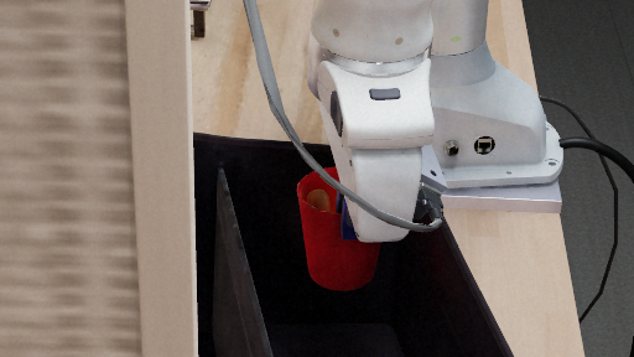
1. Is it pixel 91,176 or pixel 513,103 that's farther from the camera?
pixel 513,103
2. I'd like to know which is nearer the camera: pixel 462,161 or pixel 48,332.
pixel 48,332
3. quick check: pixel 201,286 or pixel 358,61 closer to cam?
pixel 358,61
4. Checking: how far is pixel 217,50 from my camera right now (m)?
around 1.84 m
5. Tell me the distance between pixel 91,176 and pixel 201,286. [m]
around 0.77 m
